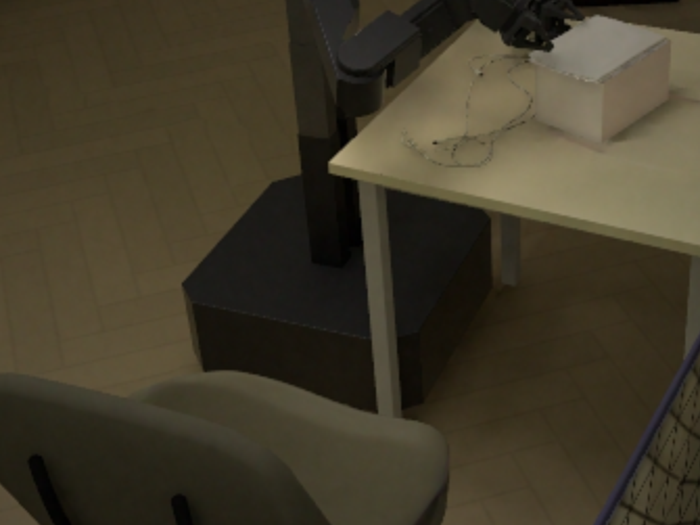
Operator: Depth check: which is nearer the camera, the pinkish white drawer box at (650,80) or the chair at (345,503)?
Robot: the chair
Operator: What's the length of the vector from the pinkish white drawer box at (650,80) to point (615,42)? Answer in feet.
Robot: ~0.3 feet
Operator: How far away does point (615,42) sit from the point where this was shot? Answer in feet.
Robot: ~9.1 feet
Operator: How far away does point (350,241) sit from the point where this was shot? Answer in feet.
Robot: ~11.2 feet
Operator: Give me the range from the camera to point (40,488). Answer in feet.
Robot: ~6.7 feet
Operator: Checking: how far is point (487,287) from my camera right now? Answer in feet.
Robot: ~11.7 feet
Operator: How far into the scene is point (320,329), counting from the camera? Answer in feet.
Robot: ~10.3 feet
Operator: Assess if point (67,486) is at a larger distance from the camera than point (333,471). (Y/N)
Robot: N
